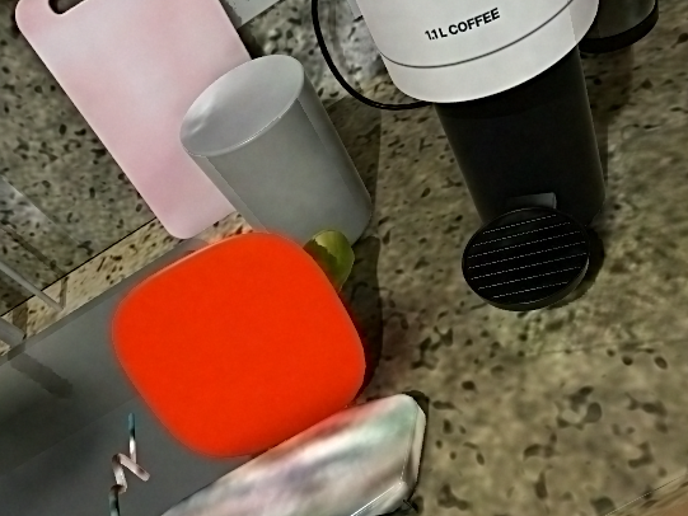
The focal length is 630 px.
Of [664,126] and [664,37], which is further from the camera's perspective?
[664,37]

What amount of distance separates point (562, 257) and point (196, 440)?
1.090 feet

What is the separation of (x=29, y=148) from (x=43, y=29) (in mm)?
151

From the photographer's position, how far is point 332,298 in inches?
19.78

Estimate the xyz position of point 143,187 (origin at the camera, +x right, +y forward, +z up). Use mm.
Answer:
(-242, 748, 85)

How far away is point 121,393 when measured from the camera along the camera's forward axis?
88.8 centimetres

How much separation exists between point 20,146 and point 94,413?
1.298 ft

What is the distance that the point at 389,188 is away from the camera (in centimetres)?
69.0

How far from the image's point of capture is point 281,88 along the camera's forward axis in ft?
1.826

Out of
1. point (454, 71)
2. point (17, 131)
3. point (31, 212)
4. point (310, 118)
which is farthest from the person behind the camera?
point (31, 212)

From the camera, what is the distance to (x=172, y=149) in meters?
0.736

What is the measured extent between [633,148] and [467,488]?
341 mm

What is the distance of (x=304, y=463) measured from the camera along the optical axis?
0.488 metres

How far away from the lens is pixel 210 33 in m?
0.692

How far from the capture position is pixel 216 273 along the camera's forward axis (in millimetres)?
487

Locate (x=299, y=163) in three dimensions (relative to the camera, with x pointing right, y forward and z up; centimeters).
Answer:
(-4.0, 56.6, 8.5)

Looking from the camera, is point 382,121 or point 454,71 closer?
point 454,71
